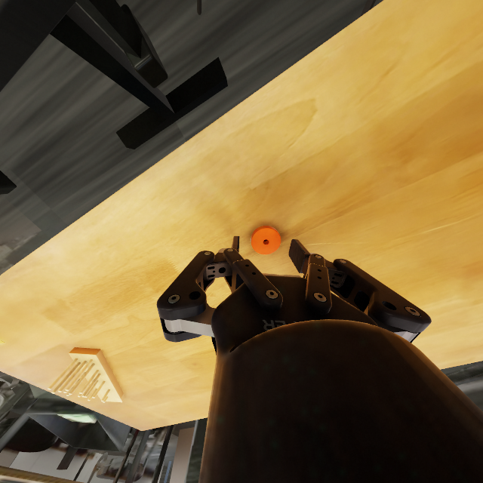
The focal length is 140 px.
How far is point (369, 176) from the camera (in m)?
0.151
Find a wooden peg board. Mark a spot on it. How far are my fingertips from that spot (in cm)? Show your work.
Where the fingertips would meet: pixel (265, 243), depth ≈ 17.2 cm
Wooden peg board: pixel (94, 364), depth ≈ 28.9 cm
Forward = object depth - fingertip depth = 28.9 - 17.2 = 11.7 cm
Right of the fingertips ≈ -32.6 cm
Down from the fingertips ≈ 24.8 cm
Distance = √(forward² + right² + down²) = √(11.7² + (-32.6)² + 24.8²) = 42.6 cm
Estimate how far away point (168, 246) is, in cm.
18.8
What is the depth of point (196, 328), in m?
0.072
